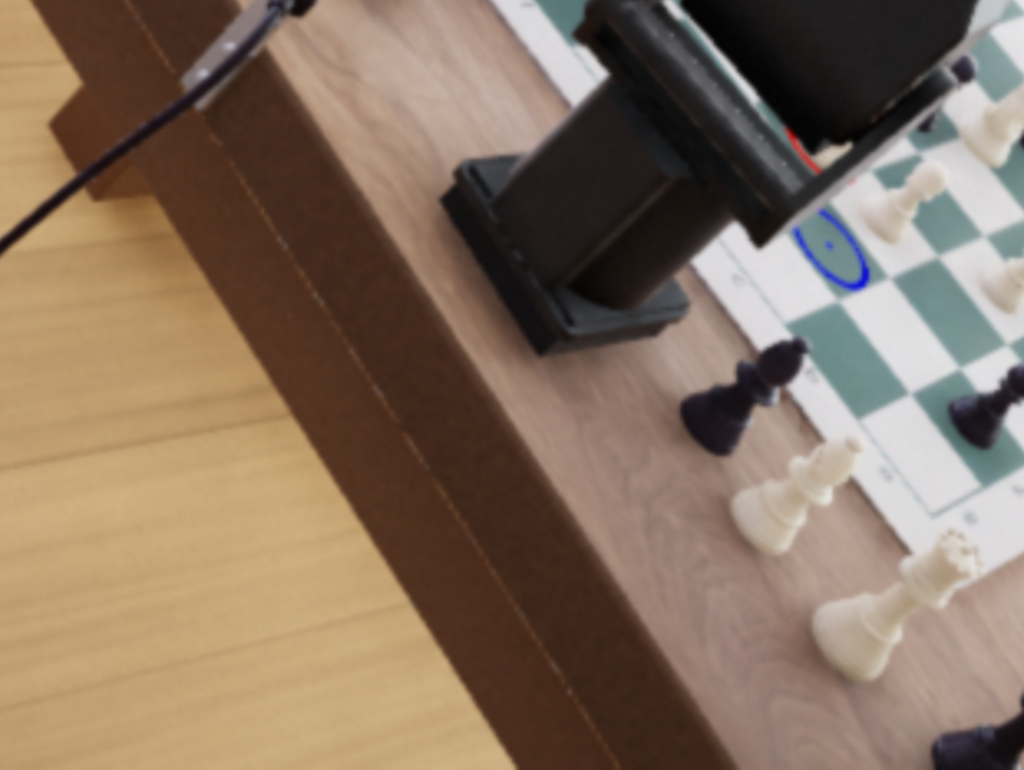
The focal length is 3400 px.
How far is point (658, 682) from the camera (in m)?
0.952
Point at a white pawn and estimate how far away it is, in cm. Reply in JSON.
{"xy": [933, 180], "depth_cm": 116.1}
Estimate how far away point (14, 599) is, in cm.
191.2
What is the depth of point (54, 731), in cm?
186.5
